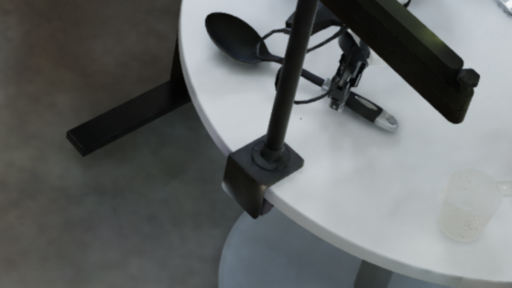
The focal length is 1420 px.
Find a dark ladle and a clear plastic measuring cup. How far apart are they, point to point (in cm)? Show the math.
Dark ladle: pixel (231, 42), depth: about 223.1 cm
Clear plastic measuring cup: pixel (478, 205), depth: about 204.9 cm
Offset across the image: about 42.4 cm
Depth offset = 223.1 - 204.9 = 18.2 cm
Total distance = sqrt(offset across the image^2 + depth offset^2) = sqrt(42.4^2 + 18.2^2) = 46.1 cm
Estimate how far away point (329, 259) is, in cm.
282.8
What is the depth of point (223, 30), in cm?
223.2
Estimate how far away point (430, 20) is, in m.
2.338
